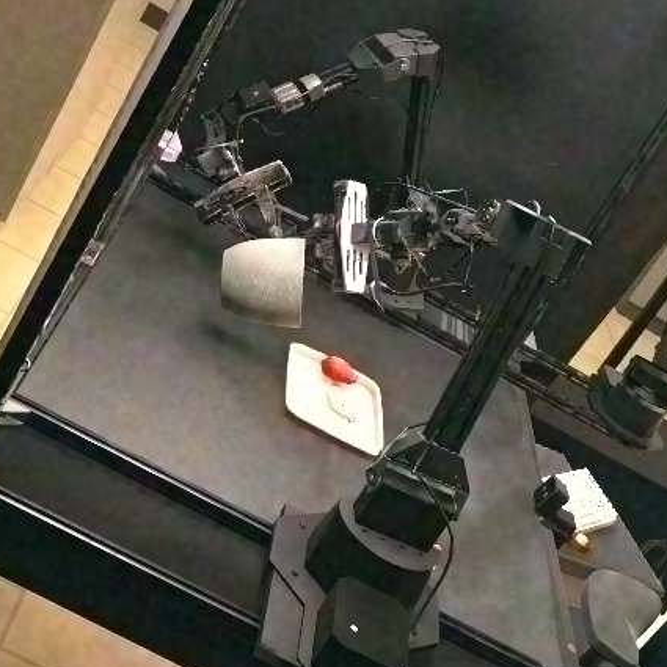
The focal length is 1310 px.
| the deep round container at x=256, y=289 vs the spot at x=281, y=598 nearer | The spot at x=281, y=598. |
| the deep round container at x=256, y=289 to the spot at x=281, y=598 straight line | 0.5 m. |
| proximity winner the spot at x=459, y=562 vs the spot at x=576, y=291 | The spot at x=459, y=562. |
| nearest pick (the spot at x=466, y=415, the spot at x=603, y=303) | The spot at x=466, y=415. |
